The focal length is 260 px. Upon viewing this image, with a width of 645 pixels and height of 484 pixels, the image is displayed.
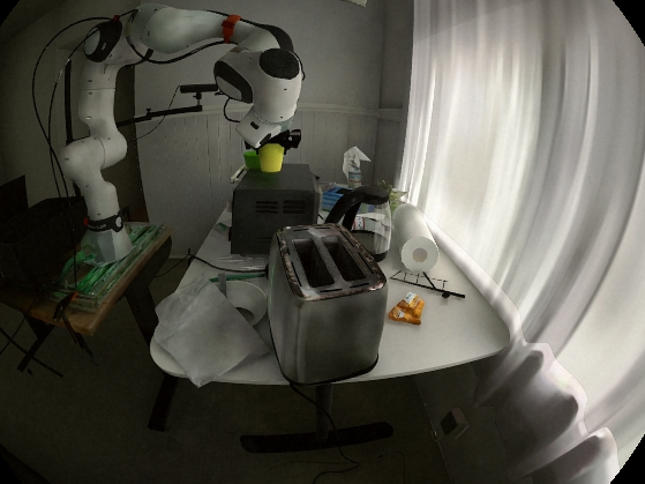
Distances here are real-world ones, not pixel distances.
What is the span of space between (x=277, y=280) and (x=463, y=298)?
0.489 m

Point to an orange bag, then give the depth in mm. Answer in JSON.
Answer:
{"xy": [410, 312], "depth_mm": 544}

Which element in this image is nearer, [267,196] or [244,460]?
[267,196]

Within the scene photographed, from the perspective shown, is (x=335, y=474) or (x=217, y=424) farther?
(x=217, y=424)

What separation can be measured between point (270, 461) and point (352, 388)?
0.520m

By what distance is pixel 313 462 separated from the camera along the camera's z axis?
77.8 centimetres

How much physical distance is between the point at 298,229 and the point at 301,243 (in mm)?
36

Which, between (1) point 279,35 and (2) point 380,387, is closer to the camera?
(1) point 279,35

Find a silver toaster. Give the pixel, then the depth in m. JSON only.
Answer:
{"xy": [307, 330], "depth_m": 0.317}

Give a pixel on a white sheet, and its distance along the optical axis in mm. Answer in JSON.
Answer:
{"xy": [209, 340], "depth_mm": 427}

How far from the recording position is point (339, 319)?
1.060 feet

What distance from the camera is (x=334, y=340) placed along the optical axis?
0.332m

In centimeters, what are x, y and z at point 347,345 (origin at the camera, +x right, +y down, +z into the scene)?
(3.6, 14.4, 34.6)

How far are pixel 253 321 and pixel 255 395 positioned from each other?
0.809 metres

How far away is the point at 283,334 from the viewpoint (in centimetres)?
35.8

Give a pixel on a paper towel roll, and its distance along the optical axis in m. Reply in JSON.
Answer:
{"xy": [413, 245], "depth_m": 0.680}

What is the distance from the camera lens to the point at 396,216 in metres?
0.870

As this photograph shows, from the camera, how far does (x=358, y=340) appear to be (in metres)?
0.351

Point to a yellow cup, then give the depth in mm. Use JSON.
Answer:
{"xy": [270, 156], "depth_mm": 661}

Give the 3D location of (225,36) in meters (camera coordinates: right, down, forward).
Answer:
(-0.206, -0.444, 0.418)

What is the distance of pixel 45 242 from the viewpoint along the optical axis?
1.837 feet

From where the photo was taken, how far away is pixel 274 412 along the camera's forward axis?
0.979 m
